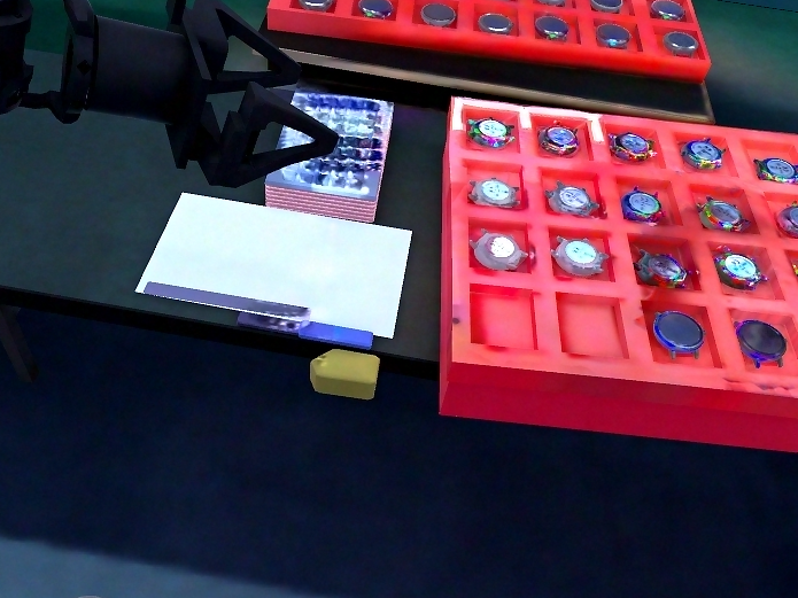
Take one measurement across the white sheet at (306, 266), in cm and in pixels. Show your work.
Actual size ≈ 25.4 cm
Endpoints: (159, 240), (401, 284)
Size in pixels = √((401 - 159)² + (284 - 240)²) = 246 px
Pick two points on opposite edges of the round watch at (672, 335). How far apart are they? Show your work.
Actual size ≈ 4.4 cm
Endpoints: (654, 335), (705, 335)
Size in pixels = 705 - 654 = 51 px
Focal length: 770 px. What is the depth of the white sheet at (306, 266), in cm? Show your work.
Distance from the camera = focal length · actual size / size in pixels = 770 · 25.4 / 246 = 79.5 cm
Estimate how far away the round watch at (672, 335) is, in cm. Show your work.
Distance from the camera = focal length · actual size / size in pixels = 770 · 4.4 / 51 = 66.4 cm
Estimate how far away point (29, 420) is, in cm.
153.5
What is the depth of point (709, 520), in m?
1.502
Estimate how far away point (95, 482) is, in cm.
146.2
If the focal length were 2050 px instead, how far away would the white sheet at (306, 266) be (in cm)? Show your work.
Distance from the camera = focal length · actual size / size in pixels = 2050 · 25.4 / 246 = 211.7 cm
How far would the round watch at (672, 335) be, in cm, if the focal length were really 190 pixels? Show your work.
Distance from the camera = focal length · actual size / size in pixels = 190 · 4.4 / 51 = 16.4 cm
